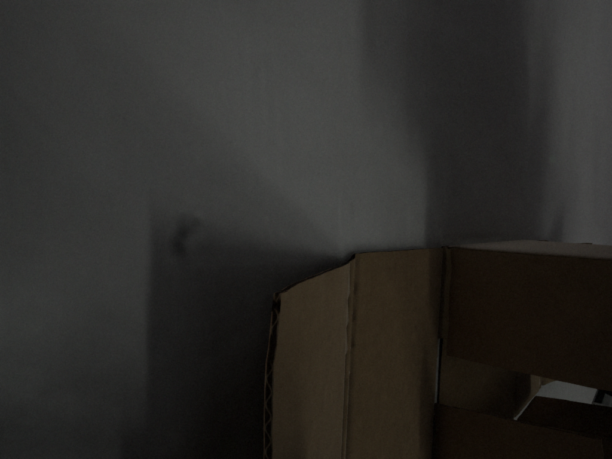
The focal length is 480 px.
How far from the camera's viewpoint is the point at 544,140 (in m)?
0.299

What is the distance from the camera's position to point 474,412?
0.172 m

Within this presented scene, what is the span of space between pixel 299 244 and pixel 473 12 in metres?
0.141

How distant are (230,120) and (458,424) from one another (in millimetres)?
142

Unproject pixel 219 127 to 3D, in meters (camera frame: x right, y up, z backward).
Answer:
(-0.017, 0.020, -0.095)

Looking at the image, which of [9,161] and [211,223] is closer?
[9,161]

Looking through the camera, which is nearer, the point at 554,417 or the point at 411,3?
the point at 411,3

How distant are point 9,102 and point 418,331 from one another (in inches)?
5.50

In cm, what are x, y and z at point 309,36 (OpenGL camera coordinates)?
(0.1, 4.6, -11.5)

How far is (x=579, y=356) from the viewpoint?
0.503 feet

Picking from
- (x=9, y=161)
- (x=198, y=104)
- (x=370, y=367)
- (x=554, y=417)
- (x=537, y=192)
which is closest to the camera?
(x=9, y=161)

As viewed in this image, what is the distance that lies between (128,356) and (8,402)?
0.061 ft

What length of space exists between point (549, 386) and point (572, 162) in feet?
0.560

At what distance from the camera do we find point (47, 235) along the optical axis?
7.1 centimetres

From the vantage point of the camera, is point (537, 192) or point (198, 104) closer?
point (198, 104)

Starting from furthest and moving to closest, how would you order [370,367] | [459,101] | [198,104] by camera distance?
1. [459,101]
2. [370,367]
3. [198,104]

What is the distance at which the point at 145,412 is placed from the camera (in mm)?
85

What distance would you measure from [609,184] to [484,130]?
1.404 feet

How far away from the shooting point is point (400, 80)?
152 millimetres

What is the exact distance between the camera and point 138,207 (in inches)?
3.23

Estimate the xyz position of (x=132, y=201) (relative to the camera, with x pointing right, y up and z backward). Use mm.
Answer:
(-29, 5, -81)

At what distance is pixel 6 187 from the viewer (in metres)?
0.066

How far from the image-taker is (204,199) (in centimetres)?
9.3
